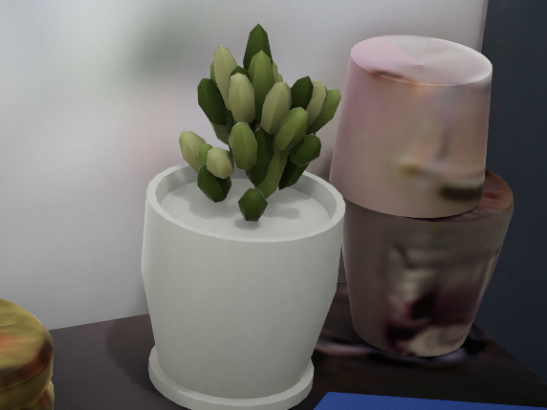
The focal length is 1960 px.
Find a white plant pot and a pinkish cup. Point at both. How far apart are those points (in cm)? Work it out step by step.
White plant pot: at (208, 217), depth ~ 68.4 cm
Pinkish cup: at (382, 161), depth ~ 70.4 cm
Gap in the image plane ~ 6.4 cm
Depth gap = 70.4 - 68.4 = 2.0 cm
Distance = sqrt(gap in the image plane**2 + depth gap**2) = sqrt(6.4**2 + 2.0**2) = 6.7 cm
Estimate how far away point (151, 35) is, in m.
0.71
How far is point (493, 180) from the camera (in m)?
0.75
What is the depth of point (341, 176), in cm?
71.8
